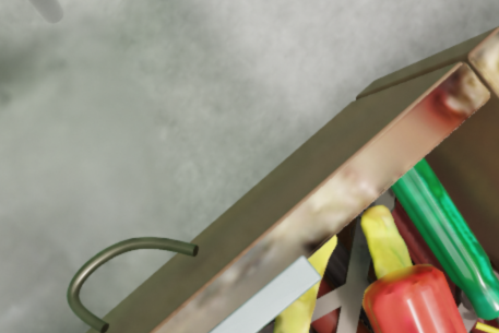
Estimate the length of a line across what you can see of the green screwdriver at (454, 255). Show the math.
Real size ~ 1.6 cm
Opposite edges: (441, 264), (478, 240)
Size in pixels = sqrt((478 - 441)**2 + (264 - 240)**2) = 44 px
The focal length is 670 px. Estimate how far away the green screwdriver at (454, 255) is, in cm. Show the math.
Depth = focal length * real size / size in pixels = 670 * 1.6 / 44 = 24.4 cm
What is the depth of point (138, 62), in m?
0.730
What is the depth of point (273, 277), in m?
0.180
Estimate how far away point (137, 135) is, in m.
0.740
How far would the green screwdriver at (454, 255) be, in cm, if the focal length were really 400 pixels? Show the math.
Depth = focal length * real size / size in pixels = 400 * 1.6 / 44 = 14.5 cm
